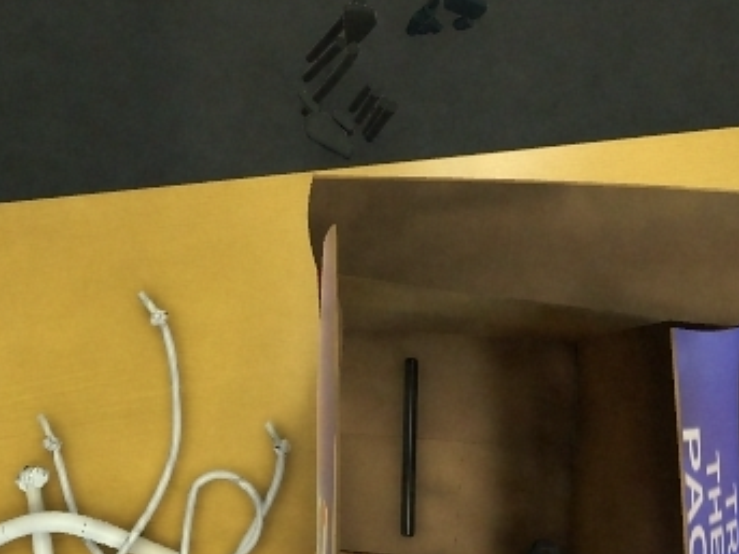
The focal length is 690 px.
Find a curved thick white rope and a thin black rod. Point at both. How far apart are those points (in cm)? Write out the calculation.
Curved thick white rope: pixel (42, 520), depth: about 47.6 cm
Thin black rod: pixel (410, 423), depth: about 47.7 cm
Offset across the image: about 26.3 cm
Depth offset = 47.7 - 47.6 = 0.1 cm
Straight-line distance = sqrt(offset across the image^2 + depth offset^2) = sqrt(26.3^2 + 0.1^2) = 26.3 cm
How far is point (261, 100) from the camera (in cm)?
155.4
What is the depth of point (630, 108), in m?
1.483
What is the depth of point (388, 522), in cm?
48.2
